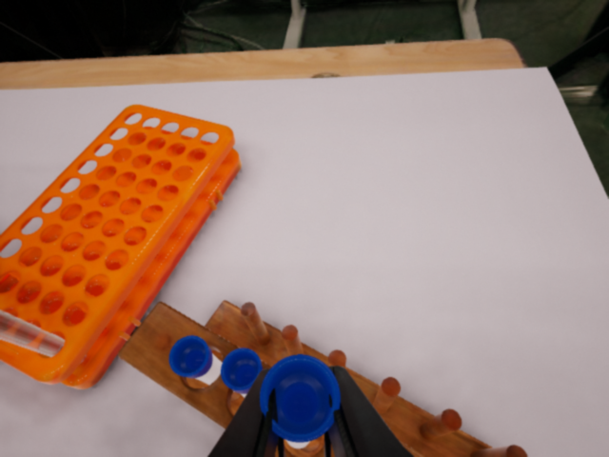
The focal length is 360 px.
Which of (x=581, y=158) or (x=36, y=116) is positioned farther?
(x=36, y=116)

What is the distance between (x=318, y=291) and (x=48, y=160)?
33.6 cm

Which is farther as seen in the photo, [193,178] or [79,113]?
[79,113]

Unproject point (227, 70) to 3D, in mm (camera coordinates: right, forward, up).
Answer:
(-104, 495, 214)

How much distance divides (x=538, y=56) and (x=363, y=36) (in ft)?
2.219

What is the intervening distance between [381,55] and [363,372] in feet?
1.340

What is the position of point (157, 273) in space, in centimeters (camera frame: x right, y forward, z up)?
(-11.7, 29.0, -3.6)

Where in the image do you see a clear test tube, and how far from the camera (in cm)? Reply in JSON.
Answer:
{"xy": [26, 331], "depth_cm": 21.0}

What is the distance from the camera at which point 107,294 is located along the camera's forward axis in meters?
0.252

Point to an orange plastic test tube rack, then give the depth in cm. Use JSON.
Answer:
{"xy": [80, 298], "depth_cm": 25.2}

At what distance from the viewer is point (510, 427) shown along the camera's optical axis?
0.231m

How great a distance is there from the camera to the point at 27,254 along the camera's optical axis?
309 mm

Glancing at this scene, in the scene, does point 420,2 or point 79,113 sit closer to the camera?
point 79,113

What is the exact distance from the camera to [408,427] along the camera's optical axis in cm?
22.2

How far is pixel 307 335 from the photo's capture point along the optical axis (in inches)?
10.72

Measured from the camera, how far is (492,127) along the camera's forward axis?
37.4 cm

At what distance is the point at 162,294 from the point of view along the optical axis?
30.0 cm

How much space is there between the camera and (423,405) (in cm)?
24.1

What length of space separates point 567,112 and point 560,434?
0.311m
